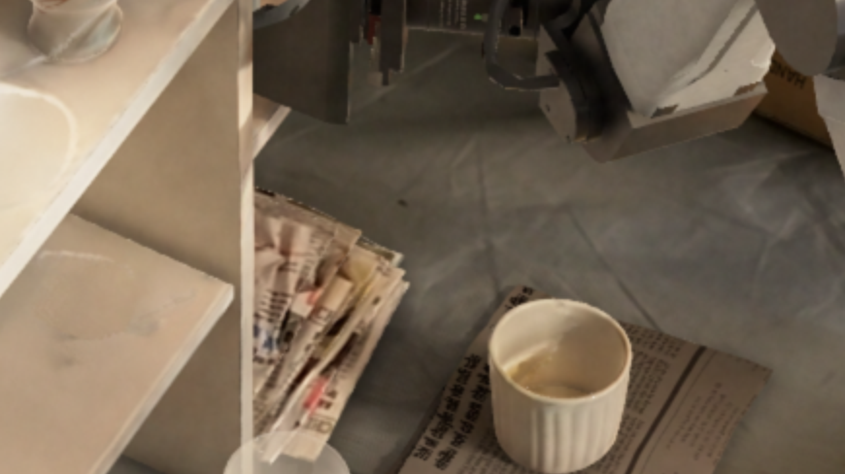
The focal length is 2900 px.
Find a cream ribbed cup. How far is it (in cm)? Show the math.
Location: (583, 360)
Opposite edges: (559, 299), (559, 473)
Apparent size = 473 - 299 = 174 px
Real size ~ 9.4 cm
Depth = focal length * real size / apparent size = 2900 * 9.4 / 174 = 156.7 cm
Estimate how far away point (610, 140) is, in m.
1.28
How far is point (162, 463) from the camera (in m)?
1.57
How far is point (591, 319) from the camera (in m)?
1.57
